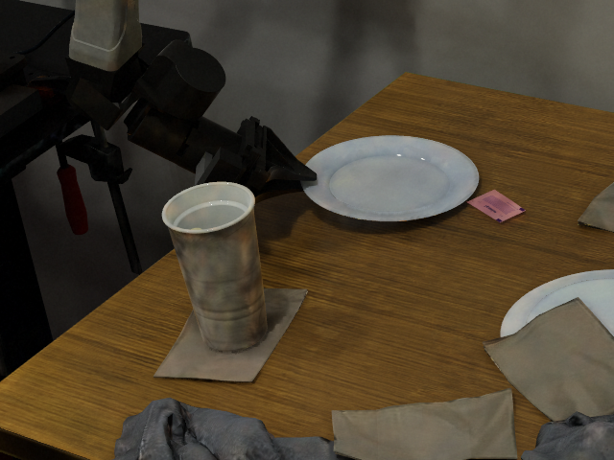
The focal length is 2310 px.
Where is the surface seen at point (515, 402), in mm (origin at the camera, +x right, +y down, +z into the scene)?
(189, 157, 2098)

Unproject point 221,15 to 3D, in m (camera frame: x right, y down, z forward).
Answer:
(-0.107, -0.268, 2.895)

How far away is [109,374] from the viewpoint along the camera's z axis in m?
2.247

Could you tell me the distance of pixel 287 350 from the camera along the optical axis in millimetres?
2234

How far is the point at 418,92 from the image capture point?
2.658 meters

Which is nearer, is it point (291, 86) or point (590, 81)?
point (590, 81)

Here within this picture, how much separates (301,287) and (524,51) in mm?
458

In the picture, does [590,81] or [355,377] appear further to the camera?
[590,81]

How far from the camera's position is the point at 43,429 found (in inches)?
85.91

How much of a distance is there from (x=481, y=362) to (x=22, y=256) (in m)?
0.655

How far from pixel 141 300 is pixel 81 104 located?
208 millimetres

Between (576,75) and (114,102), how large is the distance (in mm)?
549

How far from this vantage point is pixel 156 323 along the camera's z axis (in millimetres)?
2314

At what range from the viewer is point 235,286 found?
7.220 ft

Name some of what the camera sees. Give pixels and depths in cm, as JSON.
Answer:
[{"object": "brown napkin", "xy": [458, 439], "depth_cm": 206.0}, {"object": "white plate", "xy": [411, 184], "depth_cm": 246.1}, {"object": "cup", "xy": [240, 306], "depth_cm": 221.5}, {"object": "pink packet", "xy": [497, 204], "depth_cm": 240.3}]

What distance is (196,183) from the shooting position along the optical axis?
233.0 cm

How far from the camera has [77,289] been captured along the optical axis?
336.9 cm

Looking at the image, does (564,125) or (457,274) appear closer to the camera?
(457,274)
